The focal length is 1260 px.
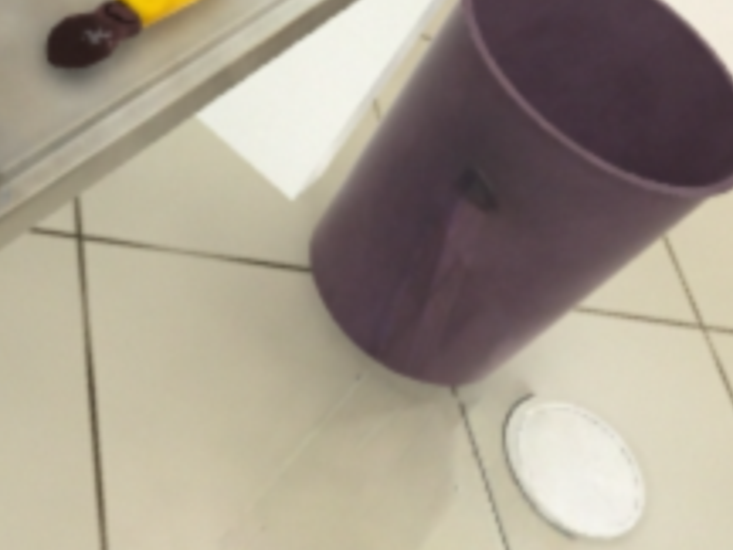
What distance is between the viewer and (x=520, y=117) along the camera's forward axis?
4.938 feet

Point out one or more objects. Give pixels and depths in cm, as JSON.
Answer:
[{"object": "white round lid", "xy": [581, 463], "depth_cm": 194.0}, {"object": "purple bin", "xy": [551, 181], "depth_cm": 153.5}, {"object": "yellow-handled scraper", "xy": [103, 39], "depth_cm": 74.9}]

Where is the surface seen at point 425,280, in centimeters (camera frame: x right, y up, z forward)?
(7.7, -0.6, 171.6)

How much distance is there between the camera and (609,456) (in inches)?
77.82

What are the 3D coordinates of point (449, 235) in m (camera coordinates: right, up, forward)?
(0.105, 0.051, 1.653)

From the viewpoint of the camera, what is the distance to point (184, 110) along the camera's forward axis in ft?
2.57

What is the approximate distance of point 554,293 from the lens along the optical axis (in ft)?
5.59

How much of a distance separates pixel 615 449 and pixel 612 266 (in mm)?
420

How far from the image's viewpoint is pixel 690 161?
1784mm

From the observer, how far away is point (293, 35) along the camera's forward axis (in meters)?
0.88

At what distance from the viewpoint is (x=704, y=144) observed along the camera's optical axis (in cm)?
177.0

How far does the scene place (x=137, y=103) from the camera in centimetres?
73.3
